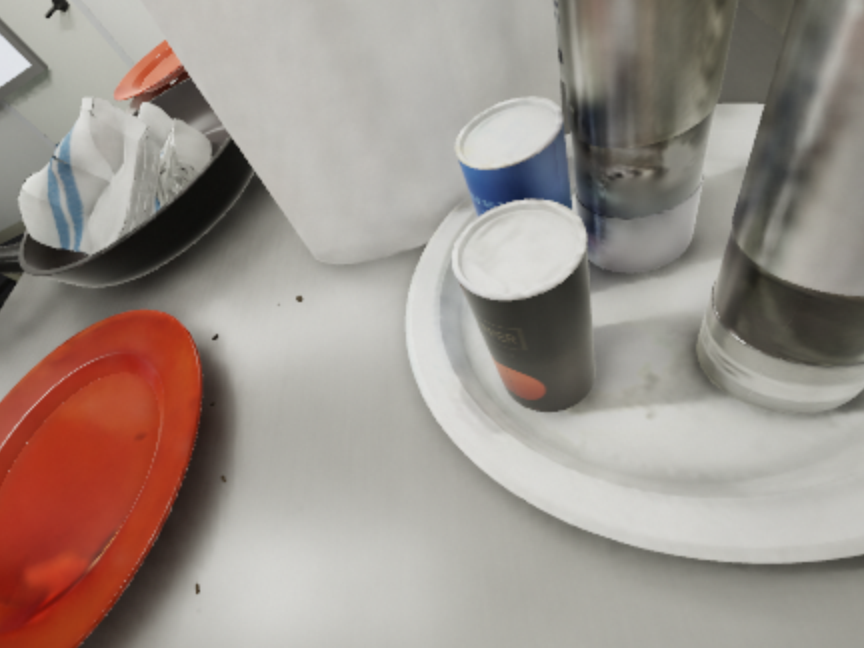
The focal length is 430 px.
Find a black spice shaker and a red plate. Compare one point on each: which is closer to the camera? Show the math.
Black spice shaker: at (525, 327), depth ≈ 13.9 cm
Red plate: at (69, 471), depth ≈ 30.9 cm
Compare the depths: 13.9 < 30.9
Closer: black spice shaker
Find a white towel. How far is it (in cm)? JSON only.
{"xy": [99, 179], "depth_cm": 41.0}
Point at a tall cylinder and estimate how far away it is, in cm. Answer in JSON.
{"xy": [633, 153], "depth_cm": 16.0}
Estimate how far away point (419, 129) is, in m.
0.228
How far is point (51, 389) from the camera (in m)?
0.362
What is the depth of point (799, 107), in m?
0.086
